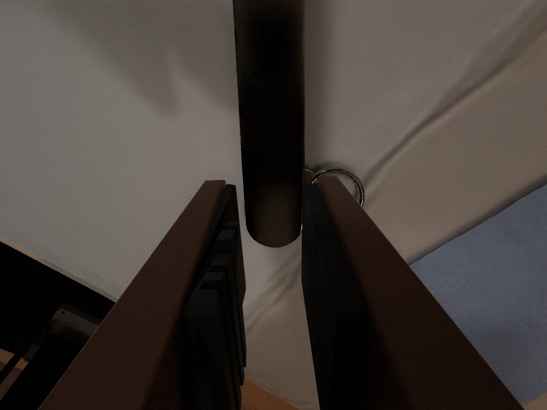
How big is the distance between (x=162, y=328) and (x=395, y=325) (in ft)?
0.070

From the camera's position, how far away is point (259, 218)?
2.58 inches

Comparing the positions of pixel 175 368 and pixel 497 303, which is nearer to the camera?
pixel 175 368

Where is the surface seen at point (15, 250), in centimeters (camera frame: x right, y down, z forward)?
(-46.2, 8.1, 54.8)

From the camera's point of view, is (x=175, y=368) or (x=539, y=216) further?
(x=539, y=216)

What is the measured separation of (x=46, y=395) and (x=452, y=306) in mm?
693

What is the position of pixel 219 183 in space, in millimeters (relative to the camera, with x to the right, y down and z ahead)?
(-11, -4, 60)

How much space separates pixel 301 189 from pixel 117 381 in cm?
4.6

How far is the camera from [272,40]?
51 mm

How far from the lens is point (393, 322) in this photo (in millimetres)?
28

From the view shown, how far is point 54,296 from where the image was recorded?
1.961 feet

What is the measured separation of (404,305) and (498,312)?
157 millimetres

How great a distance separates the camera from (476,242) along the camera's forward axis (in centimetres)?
12.9

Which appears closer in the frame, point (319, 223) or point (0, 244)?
point (319, 223)

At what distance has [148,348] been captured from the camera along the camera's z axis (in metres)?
0.026

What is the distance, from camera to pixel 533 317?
14.9 centimetres

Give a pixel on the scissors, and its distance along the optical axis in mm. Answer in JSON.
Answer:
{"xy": [307, 174], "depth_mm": 113}

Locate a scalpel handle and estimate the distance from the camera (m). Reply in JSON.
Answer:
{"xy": [271, 164], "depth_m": 0.060}

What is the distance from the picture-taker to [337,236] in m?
0.043
